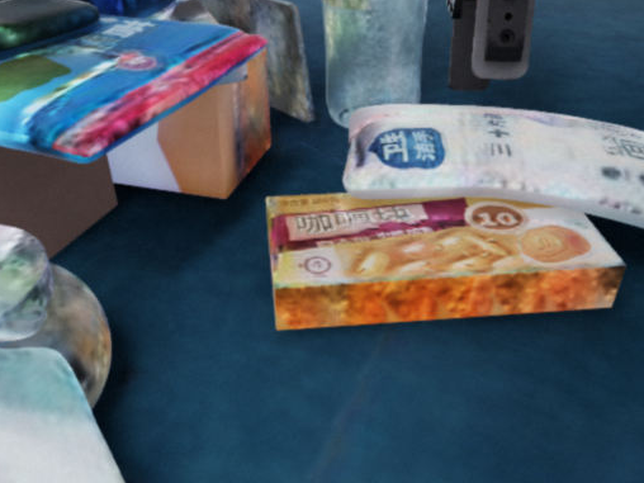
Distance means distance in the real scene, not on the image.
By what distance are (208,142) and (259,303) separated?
0.106 m

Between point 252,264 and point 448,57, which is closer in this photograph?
point 252,264

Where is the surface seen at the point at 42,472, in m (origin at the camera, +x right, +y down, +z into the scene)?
(-0.078, 0.065, 0.170)

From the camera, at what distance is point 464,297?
26.8 cm

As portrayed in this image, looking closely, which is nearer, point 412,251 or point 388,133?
point 412,251

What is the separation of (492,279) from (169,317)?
0.466 ft

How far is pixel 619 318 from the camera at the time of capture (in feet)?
0.908

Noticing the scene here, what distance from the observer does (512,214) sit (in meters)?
0.301

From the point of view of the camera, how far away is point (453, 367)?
0.252 meters

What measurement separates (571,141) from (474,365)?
0.122 m

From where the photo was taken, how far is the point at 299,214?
0.987 ft

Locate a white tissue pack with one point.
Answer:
(576, 161)

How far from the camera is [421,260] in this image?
0.270 meters

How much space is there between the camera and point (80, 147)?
0.204 metres

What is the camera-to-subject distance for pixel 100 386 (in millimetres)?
218

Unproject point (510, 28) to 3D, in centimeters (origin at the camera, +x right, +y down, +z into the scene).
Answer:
(7.5, -8.5, 25.1)

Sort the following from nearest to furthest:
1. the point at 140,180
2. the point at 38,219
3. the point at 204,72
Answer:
1. the point at 204,72
2. the point at 38,219
3. the point at 140,180

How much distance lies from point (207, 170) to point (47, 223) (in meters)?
0.091
